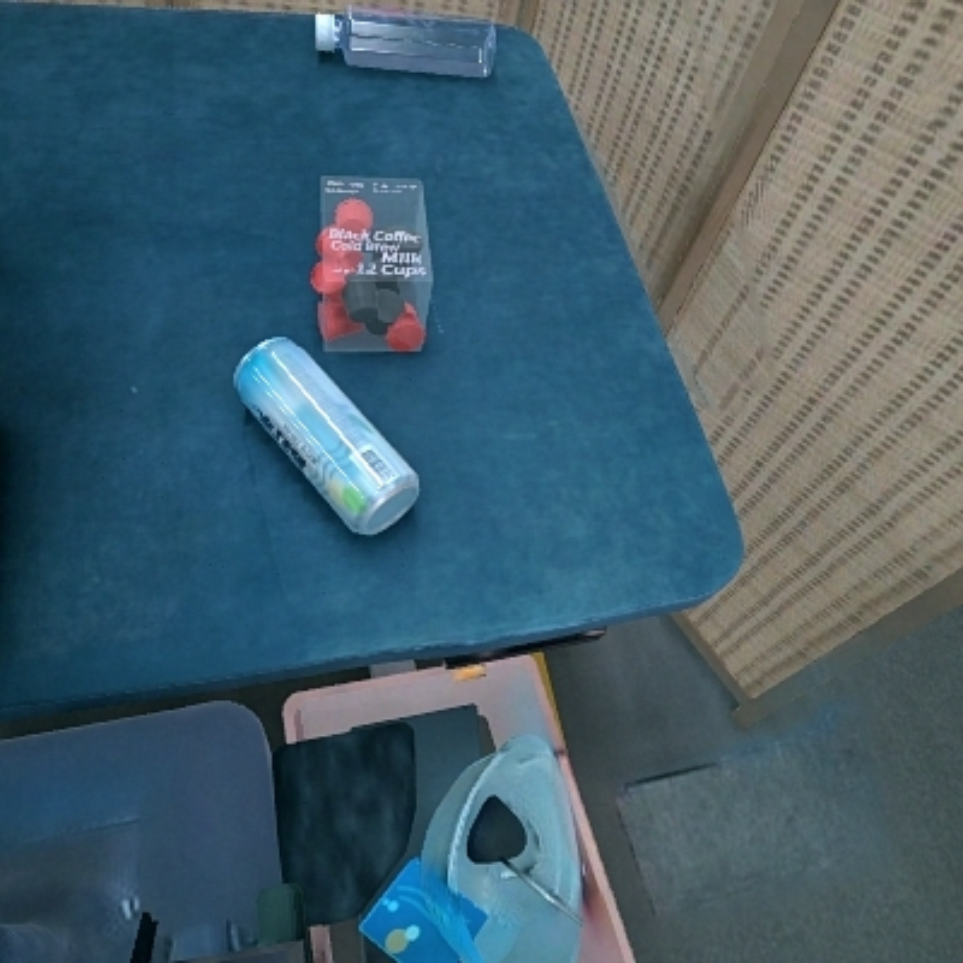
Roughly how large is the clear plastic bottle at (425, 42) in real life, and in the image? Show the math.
True span: about 16.1 cm
Endpoints: (335, 33), (495, 49)
Span in the image = sqrt((495 - 335)^2 + (49 - 33)^2) = 161 px
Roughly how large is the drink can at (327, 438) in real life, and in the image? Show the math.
True span: about 15.4 cm
Endpoints: (250, 351), (399, 519)
Span in the image = sqrt((399 - 250)^2 + (519 - 351)^2) = 225 px
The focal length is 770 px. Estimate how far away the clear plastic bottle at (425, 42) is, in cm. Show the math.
Distance = focal length * true span / span in the image = 770 * 16.1 / 161 = 77.0 cm
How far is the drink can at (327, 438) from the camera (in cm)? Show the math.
Distance = focal length * true span / span in the image = 770 * 15.4 / 225 = 52.7 cm
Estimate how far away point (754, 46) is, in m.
0.763
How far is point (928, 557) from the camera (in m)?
0.840
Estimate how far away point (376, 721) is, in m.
1.003
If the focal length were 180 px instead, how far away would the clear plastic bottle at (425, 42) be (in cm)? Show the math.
Distance = focal length * true span / span in the image = 180 * 16.1 / 161 = 18.0 cm
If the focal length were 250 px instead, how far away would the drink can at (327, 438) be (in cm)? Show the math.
Distance = focal length * true span / span in the image = 250 * 15.4 / 225 = 17.1 cm
